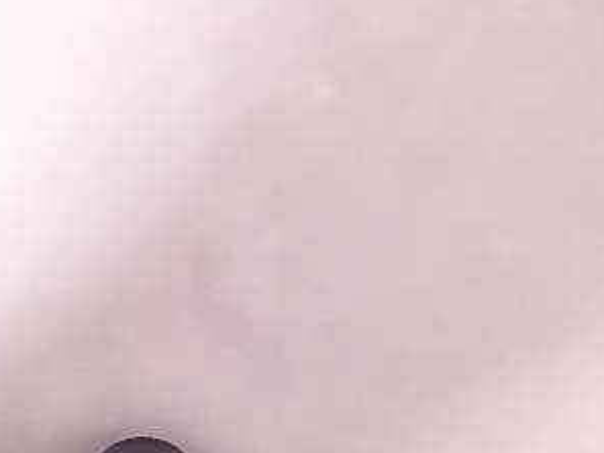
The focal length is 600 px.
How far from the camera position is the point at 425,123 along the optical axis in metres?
0.111

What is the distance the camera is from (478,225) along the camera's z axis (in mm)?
116

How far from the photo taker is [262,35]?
0.102 metres

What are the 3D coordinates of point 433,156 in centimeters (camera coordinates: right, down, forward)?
(2.5, -1.3, 11.2)

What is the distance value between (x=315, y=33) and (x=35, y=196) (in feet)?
0.186

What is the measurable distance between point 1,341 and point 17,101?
44 mm

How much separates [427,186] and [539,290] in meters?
0.035

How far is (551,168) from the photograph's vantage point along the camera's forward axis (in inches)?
4.67

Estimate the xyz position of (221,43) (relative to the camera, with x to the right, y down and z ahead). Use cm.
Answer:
(-1.3, -3.2, 10.1)

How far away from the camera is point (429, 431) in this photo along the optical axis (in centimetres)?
12.0

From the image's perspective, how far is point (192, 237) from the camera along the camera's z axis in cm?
10.3

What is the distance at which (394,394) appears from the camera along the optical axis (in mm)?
117

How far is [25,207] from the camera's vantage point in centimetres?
9.7

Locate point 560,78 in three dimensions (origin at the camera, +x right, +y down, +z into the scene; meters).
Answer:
(0.055, -0.031, 0.117)

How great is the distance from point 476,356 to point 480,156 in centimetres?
4.0

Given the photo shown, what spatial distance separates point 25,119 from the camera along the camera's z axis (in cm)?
9.6
